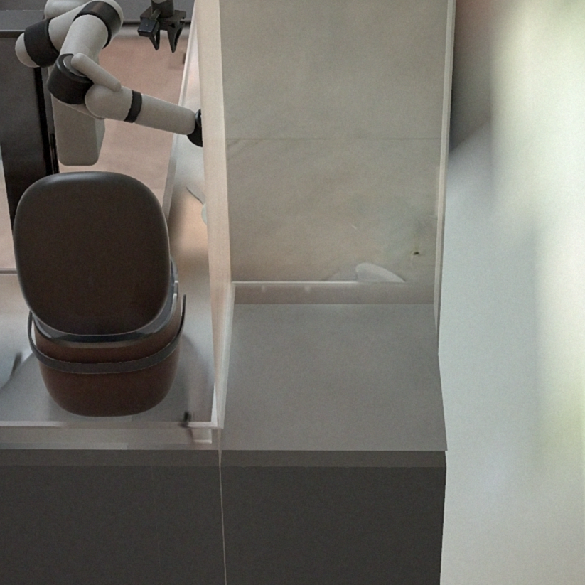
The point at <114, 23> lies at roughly 324 centimetres from the camera.
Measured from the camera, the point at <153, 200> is 274 centimetres away.
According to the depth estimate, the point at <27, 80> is 350 centimetres from the camera.
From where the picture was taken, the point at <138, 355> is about 292 centimetres away.
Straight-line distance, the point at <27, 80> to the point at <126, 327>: 88 centimetres.
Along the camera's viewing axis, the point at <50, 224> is 274 centimetres out.
